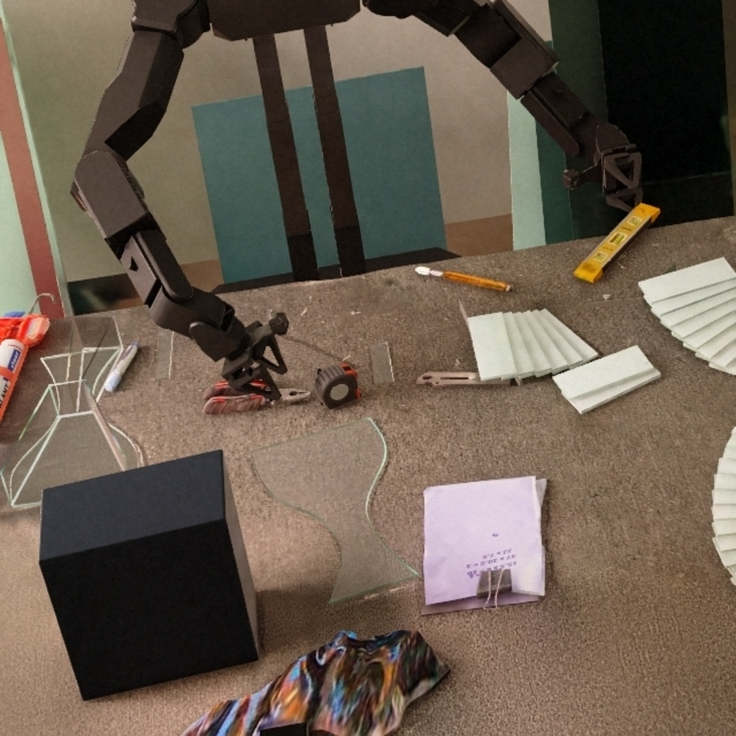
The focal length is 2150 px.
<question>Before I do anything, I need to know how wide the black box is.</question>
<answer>0.30 metres</answer>
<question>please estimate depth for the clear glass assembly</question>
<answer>3.60 metres</answer>
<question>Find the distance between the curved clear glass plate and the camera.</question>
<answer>3.45 metres</answer>
